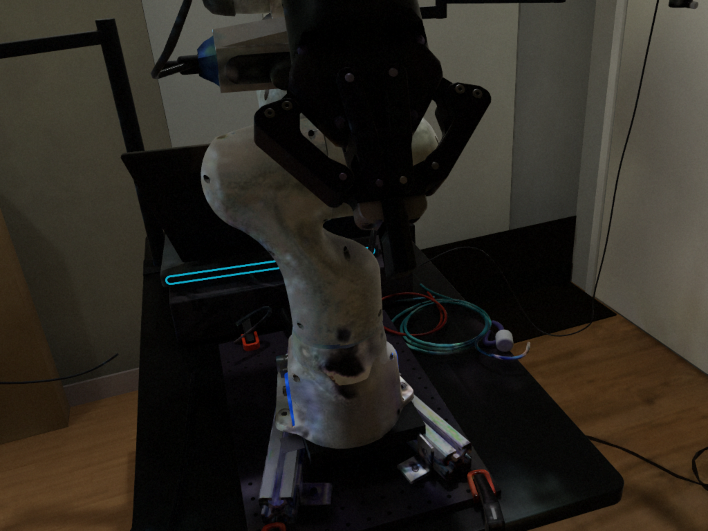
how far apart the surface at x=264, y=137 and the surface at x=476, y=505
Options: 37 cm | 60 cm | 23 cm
60 cm
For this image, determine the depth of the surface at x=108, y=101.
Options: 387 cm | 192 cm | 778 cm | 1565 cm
192 cm
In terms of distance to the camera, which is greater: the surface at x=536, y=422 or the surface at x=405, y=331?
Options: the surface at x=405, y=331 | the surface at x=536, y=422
the surface at x=405, y=331
